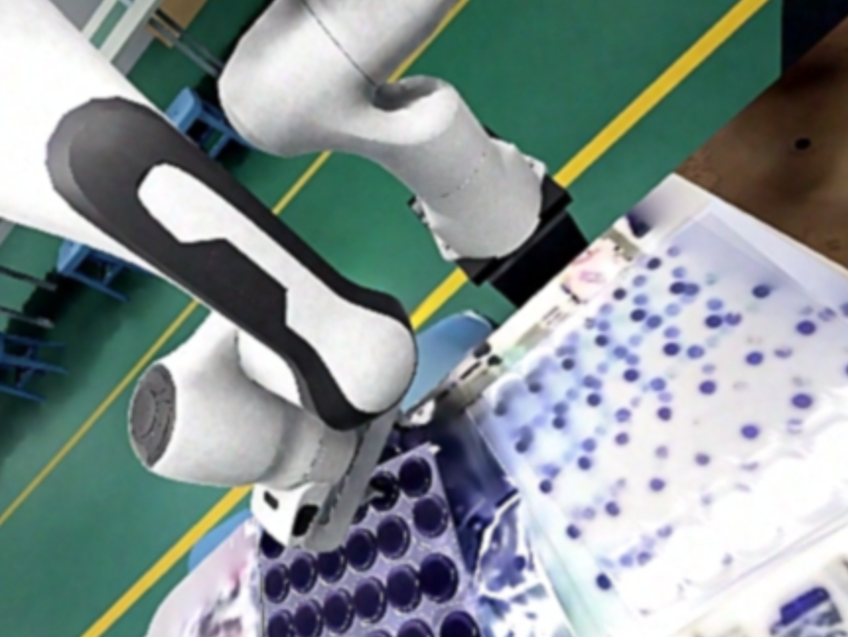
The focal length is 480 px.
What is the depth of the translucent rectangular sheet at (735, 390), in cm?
44.3
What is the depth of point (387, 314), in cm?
31.9
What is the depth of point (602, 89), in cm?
160.0
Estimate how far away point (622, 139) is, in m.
1.492
